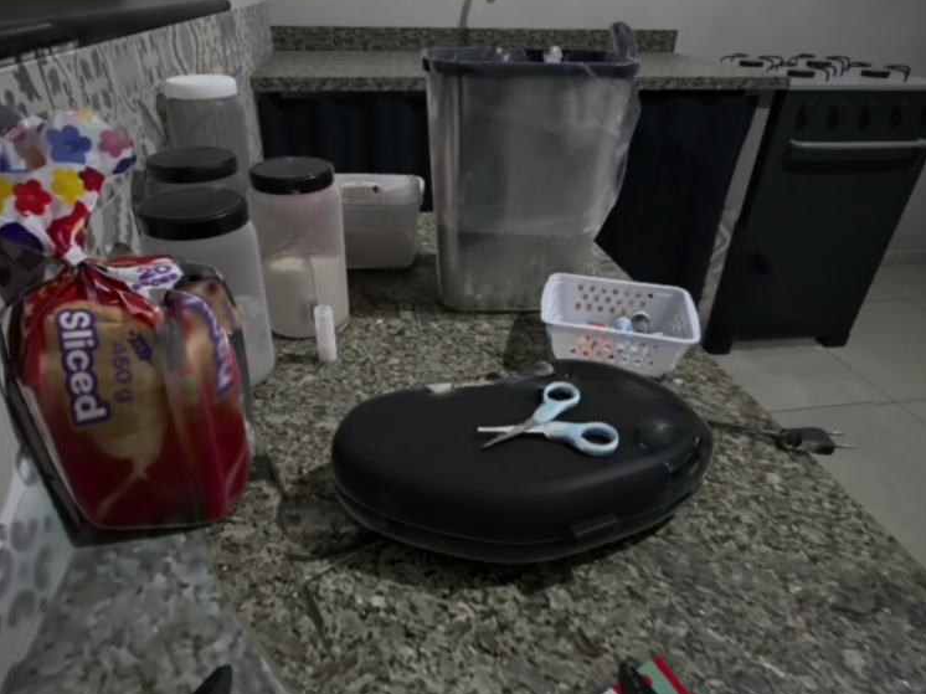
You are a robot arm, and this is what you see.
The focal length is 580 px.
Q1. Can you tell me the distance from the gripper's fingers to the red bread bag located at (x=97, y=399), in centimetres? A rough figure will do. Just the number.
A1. 29

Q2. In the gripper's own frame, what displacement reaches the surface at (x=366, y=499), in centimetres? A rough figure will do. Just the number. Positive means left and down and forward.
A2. [4, 9, 23]

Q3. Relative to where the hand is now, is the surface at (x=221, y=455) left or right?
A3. left

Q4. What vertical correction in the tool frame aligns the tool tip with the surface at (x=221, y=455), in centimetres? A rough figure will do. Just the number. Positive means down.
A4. 7

